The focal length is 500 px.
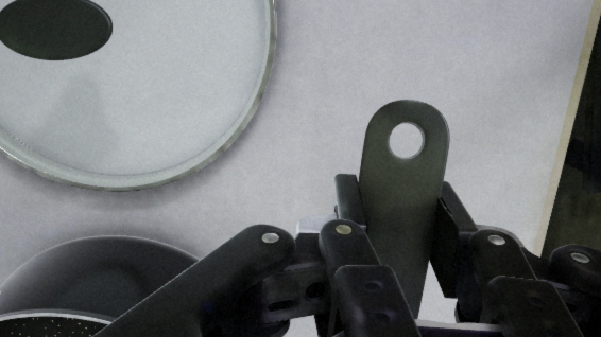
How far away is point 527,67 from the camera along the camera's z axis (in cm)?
33.1

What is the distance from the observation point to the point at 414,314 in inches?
6.47

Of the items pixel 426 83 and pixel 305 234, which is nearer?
pixel 305 234

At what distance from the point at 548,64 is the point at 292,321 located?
272 millimetres

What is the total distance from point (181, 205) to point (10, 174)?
0.420 ft

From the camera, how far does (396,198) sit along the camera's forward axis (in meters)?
0.154

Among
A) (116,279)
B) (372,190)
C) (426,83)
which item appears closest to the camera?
(372,190)

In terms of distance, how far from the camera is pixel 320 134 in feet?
1.154

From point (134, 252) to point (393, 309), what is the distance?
0.946ft

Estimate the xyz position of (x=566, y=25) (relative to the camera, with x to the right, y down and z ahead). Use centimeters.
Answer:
(17.2, -9.2, 32.2)

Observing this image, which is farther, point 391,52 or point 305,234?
point 391,52

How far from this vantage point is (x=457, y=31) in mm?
325

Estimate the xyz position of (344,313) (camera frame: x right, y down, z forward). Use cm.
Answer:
(0.8, 2.7, 9.2)

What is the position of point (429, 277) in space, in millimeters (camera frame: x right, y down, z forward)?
(101, 86, 391)

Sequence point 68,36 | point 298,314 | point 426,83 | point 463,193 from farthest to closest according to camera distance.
point 463,193 → point 426,83 → point 68,36 → point 298,314

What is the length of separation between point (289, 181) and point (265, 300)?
248mm

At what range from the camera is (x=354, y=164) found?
359 millimetres

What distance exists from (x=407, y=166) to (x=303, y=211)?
22.6 cm

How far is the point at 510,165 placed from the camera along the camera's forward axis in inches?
14.02

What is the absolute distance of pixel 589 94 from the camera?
0.714 meters

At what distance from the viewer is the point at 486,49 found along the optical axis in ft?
1.076

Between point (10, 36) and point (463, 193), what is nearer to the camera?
point (10, 36)

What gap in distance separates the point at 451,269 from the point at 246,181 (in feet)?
0.799
